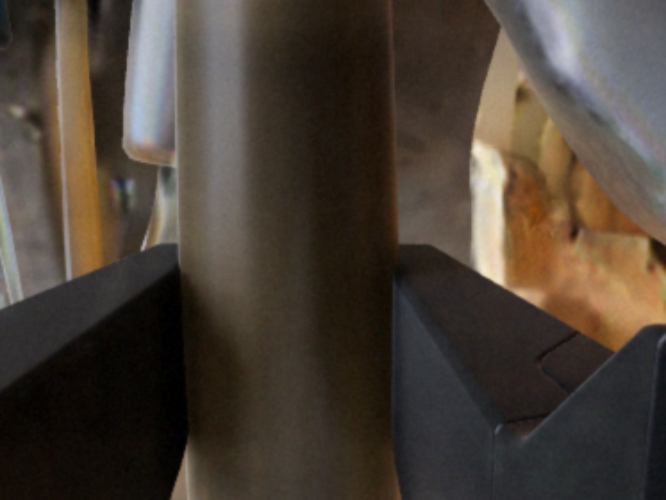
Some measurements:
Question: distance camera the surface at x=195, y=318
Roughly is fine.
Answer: 4 inches.

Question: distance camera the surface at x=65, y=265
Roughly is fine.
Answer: 10 inches.

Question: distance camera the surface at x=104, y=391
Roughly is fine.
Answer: 3 inches.

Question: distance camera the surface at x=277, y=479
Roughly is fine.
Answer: 4 inches.

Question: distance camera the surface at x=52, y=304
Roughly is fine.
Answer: 3 inches.

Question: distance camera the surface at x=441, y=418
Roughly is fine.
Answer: 3 inches.

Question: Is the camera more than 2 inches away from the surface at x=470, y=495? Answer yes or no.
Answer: yes

